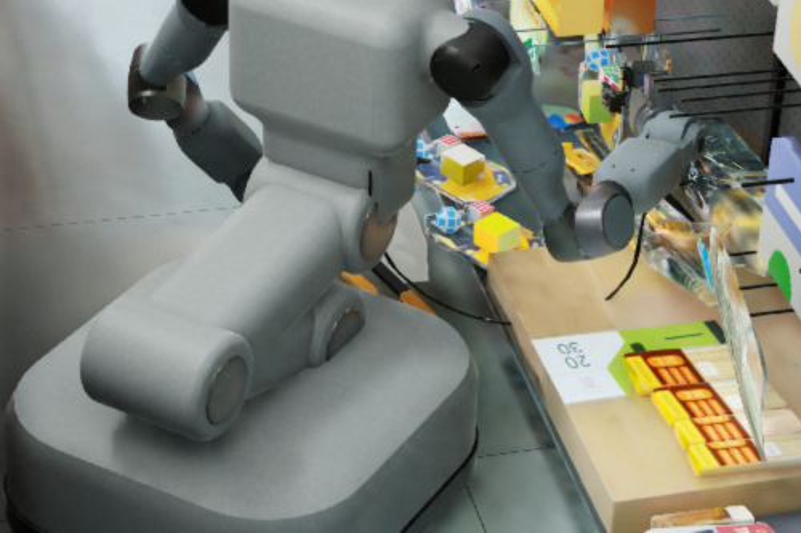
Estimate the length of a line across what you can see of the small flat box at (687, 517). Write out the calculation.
True size ≈ 14.4 cm
Endpoints: (652, 520), (751, 514)
Size in pixels = √((751 − 652)² + (520 − 514)²) = 99 px
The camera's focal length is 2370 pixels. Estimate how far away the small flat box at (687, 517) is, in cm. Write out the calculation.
Depth = focal length × true size ÷ size in pixels = 2370 × 14.4 ÷ 99 = 344.7 cm
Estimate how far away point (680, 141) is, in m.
3.83
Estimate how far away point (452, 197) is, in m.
4.13
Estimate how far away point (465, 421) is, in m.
3.56
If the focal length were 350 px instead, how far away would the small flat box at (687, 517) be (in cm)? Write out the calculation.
Depth = focal length × true size ÷ size in pixels = 350 × 14.4 ÷ 99 = 50.9 cm
